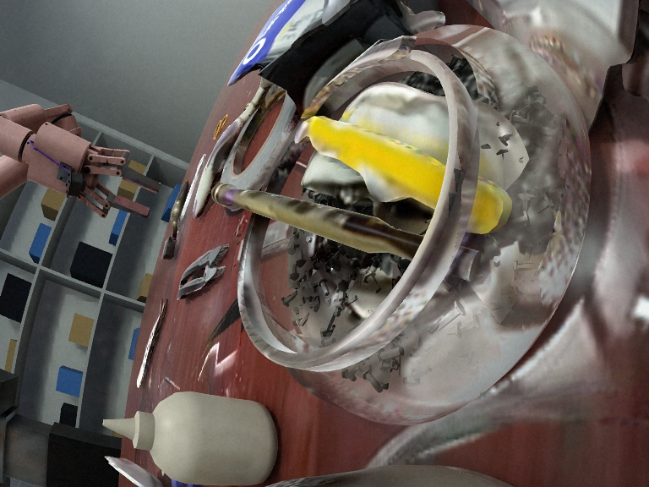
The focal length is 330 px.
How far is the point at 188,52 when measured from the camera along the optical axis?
1.675m

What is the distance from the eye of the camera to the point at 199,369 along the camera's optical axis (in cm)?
21.0

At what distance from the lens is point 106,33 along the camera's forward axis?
1.468 m

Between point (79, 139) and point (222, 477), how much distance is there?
0.447m

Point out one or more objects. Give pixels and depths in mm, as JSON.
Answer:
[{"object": "screwdriver", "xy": [379, 238], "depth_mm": 77}, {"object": "small white squeeze bottle", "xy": [224, 440], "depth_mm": 100}, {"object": "thread snips", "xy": [188, 287], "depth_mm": 264}, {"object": "white toothbrush", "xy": [233, 134], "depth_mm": 289}]

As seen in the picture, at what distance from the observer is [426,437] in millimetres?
73

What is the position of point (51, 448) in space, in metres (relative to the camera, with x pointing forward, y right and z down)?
(0.398, -0.530, 0.397)

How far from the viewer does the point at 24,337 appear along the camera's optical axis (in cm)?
134.4

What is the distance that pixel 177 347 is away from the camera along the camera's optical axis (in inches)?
10.60

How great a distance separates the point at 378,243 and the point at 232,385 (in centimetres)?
13.0

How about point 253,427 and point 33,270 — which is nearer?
point 253,427

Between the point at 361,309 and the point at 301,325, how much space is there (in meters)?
0.027

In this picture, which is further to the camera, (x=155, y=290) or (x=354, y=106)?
(x=155, y=290)

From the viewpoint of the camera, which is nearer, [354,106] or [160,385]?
[354,106]

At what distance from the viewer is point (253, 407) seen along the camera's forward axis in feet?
0.398

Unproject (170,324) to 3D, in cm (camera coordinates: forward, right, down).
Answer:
(31.8, -16.3, 8.5)

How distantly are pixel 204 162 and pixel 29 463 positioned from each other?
2.261ft

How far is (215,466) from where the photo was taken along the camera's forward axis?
0.312 ft
